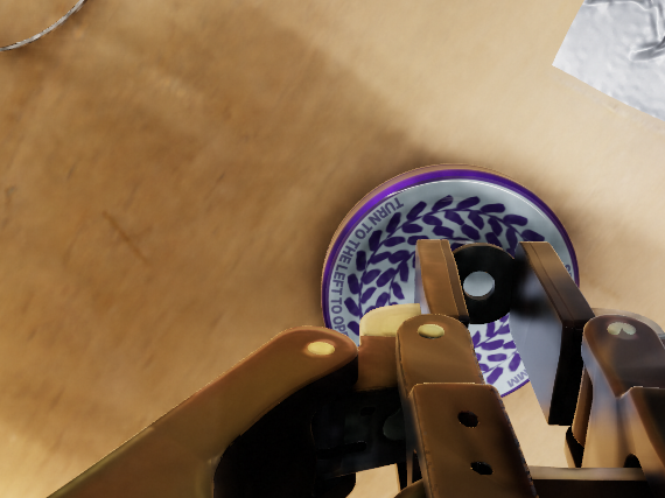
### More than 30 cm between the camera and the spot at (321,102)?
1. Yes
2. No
2

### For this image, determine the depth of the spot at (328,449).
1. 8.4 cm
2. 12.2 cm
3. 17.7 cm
2

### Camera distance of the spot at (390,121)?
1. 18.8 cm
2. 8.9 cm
1

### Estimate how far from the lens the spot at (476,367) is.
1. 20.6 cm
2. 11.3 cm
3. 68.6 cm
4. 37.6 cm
2

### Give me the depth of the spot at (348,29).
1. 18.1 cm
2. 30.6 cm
1

